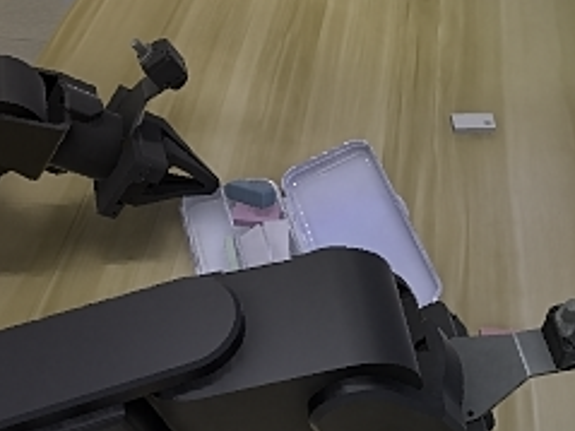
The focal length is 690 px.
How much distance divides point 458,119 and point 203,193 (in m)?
0.276

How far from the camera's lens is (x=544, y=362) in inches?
12.63

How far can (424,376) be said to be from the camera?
0.297 meters

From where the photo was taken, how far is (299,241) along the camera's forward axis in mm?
609

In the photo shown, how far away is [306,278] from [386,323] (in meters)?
0.038

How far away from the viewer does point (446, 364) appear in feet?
0.979

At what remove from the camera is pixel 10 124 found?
528 millimetres

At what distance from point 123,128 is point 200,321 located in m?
0.348

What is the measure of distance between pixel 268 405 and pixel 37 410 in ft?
0.269

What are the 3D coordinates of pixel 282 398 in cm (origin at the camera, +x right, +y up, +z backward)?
(0.0, -7.3, -26.5)

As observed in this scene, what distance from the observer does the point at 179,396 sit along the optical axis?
0.259m

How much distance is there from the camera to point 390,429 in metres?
0.281

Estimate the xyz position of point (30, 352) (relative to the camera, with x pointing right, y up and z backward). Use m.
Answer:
(-0.093, -0.053, -0.270)

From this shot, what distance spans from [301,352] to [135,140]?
354 millimetres

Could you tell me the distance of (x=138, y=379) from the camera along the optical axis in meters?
0.254

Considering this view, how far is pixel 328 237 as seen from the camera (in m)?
0.616

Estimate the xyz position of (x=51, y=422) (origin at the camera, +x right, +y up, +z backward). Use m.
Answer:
(-0.083, -0.077, -0.257)
